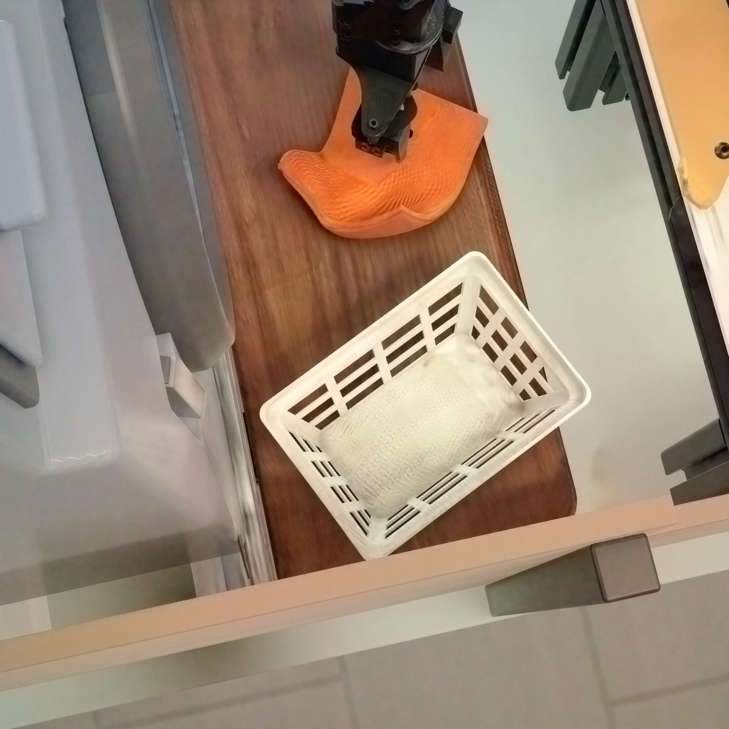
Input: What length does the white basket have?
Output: 147 millimeters
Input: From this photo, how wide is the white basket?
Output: 100 millimeters
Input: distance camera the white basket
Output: 688 millimeters
